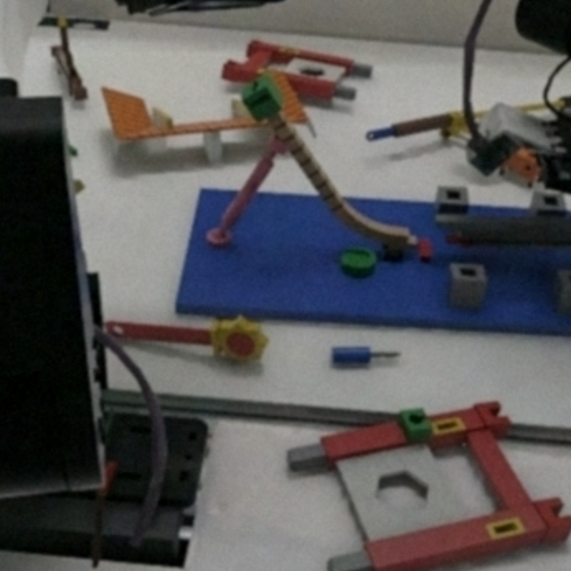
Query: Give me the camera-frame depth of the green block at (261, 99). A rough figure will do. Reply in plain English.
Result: The camera is 72 cm from the green block at (261, 99).
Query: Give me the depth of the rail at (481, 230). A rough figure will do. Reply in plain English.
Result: The camera is 79 cm from the rail at (481, 230).
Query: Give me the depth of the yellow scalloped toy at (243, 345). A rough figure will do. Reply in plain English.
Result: The camera is 69 cm from the yellow scalloped toy at (243, 345).
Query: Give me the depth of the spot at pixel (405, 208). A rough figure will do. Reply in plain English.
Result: The camera is 87 cm from the spot at pixel (405, 208).
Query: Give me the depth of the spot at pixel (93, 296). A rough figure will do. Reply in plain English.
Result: The camera is 53 cm from the spot at pixel (93, 296).
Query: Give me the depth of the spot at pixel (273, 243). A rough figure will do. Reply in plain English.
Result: The camera is 82 cm from the spot at pixel (273, 243).
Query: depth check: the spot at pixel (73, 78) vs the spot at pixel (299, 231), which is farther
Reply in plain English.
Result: the spot at pixel (73, 78)
